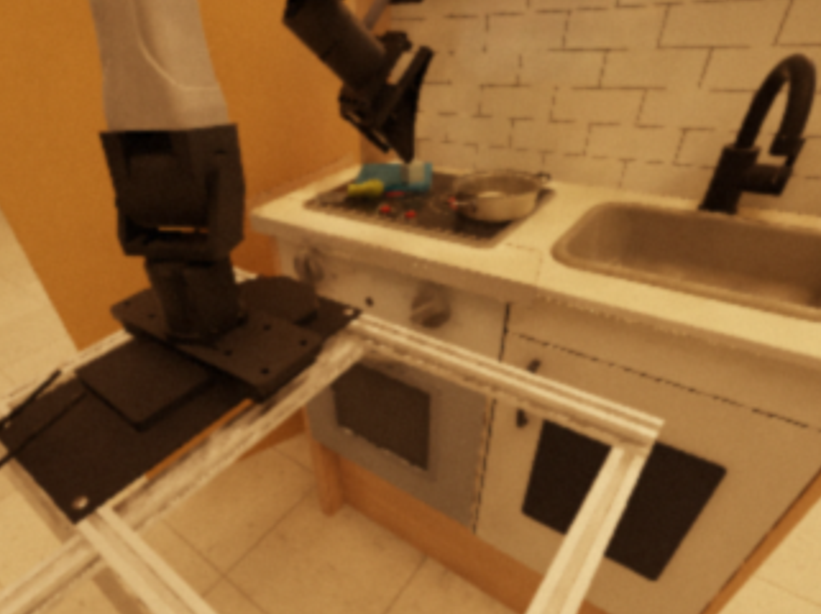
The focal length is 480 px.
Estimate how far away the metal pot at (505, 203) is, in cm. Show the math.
Physical size ≈ 10.5 cm
Edge pixels: (440, 194), (537, 194)
Apparent size = 537 − 440 = 97 px
Depth = focal length × physical size / apparent size = 480 × 10.5 / 97 = 52.0 cm
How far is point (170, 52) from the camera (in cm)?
27.8
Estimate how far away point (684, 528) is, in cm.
48.1
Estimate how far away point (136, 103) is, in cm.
29.3
